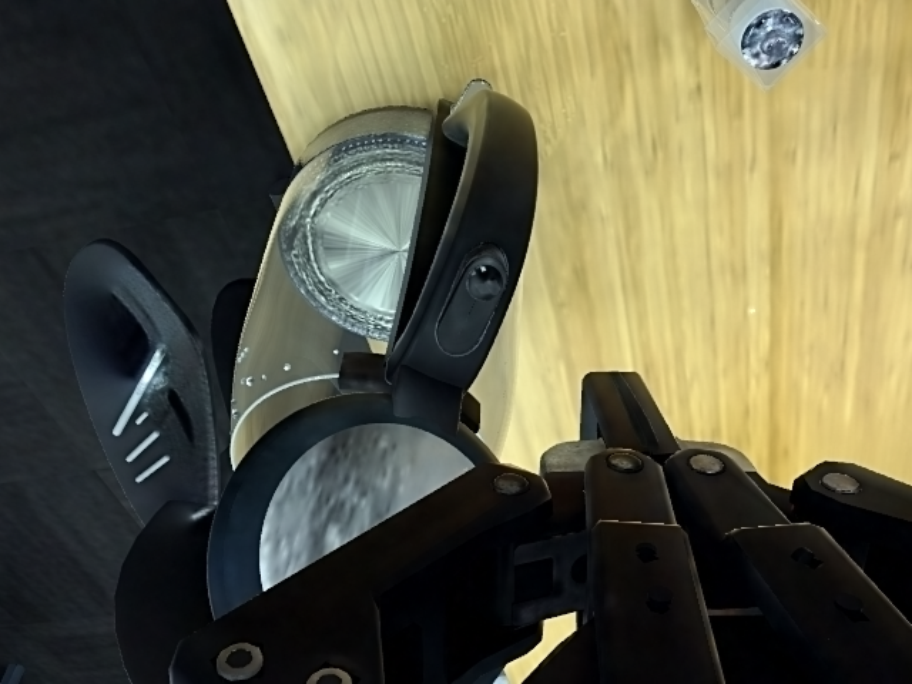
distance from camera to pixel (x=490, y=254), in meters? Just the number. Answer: 0.30
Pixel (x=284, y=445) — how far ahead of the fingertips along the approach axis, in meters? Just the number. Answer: 0.09
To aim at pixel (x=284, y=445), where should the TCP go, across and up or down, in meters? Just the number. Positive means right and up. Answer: (-0.09, -0.06)
